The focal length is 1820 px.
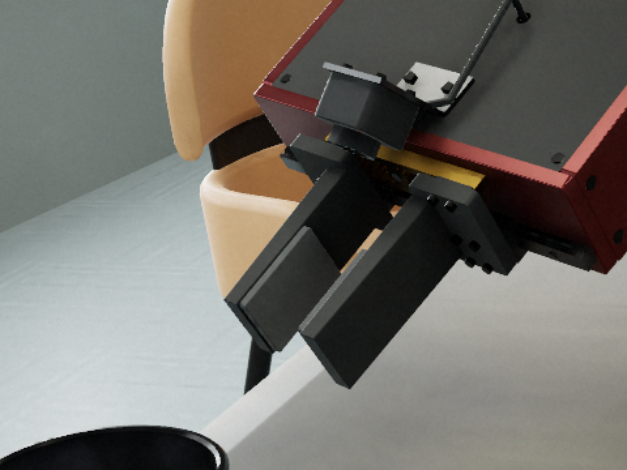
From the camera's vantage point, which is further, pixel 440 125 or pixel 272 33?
pixel 272 33

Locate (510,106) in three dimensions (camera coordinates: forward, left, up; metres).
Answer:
(0.600, -0.065, 0.042)

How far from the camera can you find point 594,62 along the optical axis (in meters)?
0.60

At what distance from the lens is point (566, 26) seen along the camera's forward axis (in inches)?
24.15

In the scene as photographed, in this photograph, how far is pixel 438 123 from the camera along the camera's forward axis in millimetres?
610

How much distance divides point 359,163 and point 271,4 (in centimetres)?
182.8

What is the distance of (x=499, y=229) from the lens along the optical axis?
23.59 inches

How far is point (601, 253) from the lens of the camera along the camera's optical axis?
1.922 feet

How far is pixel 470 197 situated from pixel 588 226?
1.52 inches

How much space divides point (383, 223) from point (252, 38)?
5.862 ft

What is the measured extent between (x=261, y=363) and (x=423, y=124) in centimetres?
179.8

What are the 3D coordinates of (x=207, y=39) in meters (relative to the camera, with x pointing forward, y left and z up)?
(2.316, 0.135, 0.249)

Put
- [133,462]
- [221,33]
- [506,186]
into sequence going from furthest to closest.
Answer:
1. [221,33]
2. [133,462]
3. [506,186]

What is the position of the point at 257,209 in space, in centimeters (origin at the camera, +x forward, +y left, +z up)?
(214.1, 6.5, 3.0)

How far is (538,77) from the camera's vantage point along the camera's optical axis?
603 millimetres

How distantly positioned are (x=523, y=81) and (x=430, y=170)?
0.141ft

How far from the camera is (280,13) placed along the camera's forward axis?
244.5 cm

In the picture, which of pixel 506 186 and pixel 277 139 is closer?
pixel 506 186

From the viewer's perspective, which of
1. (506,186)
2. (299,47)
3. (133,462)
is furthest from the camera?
(299,47)

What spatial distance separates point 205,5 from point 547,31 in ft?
5.69

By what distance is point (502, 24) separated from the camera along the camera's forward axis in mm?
629

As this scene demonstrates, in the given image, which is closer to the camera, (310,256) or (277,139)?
(310,256)

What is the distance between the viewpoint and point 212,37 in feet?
7.65
